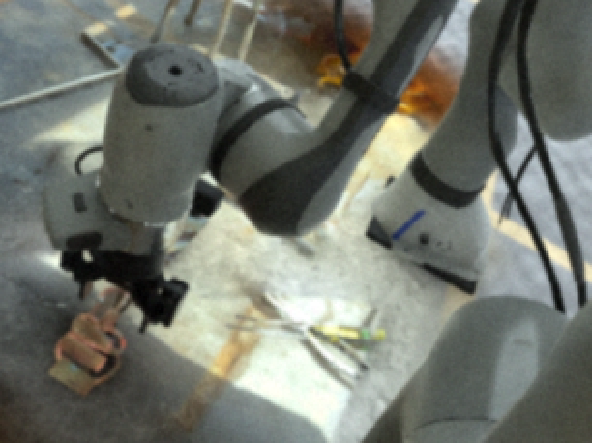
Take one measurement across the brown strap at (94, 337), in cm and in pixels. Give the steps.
Real size ≈ 6.6 cm
Opposite edges: (71, 323), (120, 353)
Apparent size = √((120 − 71)² + (353 − 323)²) = 57 px
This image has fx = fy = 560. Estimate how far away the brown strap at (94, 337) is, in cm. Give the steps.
Distance from the camera = focal length × real size ÷ apparent size = 560 × 6.6 ÷ 57 = 64.8 cm
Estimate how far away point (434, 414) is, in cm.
32.8
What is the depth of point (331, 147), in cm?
45.4
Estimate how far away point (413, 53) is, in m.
0.437
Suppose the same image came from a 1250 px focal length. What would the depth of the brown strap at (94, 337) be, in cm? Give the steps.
Distance from the camera = focal length × real size ÷ apparent size = 1250 × 6.6 ÷ 57 = 144.7 cm
